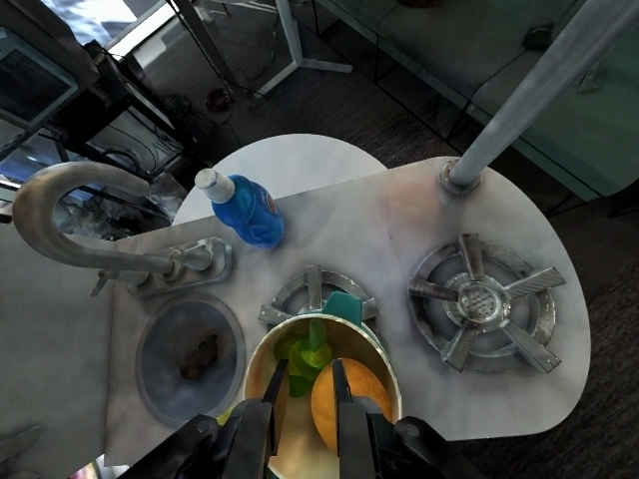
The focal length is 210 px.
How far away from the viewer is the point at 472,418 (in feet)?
0.676

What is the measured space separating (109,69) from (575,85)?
7.921ft

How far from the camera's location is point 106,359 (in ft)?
0.955

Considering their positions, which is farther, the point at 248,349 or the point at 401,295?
the point at 248,349

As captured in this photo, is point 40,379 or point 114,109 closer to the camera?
point 40,379

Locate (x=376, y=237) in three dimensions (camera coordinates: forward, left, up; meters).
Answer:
(0.260, -0.071, 0.003)

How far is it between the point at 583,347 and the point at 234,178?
373mm

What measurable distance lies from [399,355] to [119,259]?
1.026 feet

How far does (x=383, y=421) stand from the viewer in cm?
8.5

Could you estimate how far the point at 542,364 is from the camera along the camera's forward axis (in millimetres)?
184

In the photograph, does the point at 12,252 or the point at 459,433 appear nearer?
the point at 459,433

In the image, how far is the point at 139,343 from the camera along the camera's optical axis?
28.9cm

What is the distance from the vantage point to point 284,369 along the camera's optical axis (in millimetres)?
114

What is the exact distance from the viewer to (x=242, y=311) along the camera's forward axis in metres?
0.273

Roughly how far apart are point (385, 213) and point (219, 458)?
0.250 m

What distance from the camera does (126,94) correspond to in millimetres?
1097

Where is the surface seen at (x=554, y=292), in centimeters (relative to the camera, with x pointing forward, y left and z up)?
(21.4, -24.1, -5.5)
